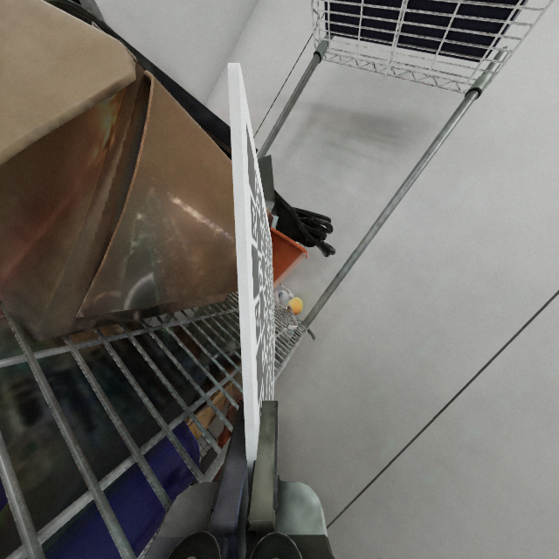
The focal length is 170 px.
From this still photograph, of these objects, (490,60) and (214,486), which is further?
(490,60)

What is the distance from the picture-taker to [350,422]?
1.846 feet

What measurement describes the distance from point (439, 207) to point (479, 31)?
1.219 feet

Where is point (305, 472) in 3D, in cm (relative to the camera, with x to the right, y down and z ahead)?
(9.3, 69.2, 60.1)

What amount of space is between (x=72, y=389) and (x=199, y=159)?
18.85 inches

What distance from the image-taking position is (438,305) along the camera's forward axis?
0.504 metres

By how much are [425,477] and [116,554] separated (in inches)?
28.93

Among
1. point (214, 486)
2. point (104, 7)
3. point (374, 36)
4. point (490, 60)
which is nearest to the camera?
point (214, 486)

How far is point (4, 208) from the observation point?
131 millimetres

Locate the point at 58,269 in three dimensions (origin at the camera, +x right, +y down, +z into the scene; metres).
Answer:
(-0.157, -0.007, 0.118)

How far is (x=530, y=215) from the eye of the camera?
451 mm

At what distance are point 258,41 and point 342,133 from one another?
27.09 inches

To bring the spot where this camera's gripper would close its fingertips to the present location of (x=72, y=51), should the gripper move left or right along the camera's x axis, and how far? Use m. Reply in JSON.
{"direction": "left", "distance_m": 0.093}

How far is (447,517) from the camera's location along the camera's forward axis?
46.7 centimetres

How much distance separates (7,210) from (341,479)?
941 millimetres

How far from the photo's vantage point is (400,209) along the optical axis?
1.818 feet

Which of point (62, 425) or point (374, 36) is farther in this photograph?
point (374, 36)

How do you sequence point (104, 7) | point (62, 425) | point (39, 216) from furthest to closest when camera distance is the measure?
point (104, 7) → point (39, 216) → point (62, 425)

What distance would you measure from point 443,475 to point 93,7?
106.8 centimetres

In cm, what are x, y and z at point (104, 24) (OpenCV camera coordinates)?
(-13.0, -18.9, 12.4)

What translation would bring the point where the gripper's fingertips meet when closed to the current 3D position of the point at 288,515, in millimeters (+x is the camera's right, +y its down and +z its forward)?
(11, -5, -34)

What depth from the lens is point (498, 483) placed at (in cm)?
43.9

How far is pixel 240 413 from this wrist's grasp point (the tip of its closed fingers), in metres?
0.015

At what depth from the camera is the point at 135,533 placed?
0.289 meters

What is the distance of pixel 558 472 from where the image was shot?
1.332 ft

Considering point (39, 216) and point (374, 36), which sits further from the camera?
point (374, 36)

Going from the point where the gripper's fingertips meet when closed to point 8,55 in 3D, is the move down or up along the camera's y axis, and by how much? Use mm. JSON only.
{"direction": "up", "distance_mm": 173}
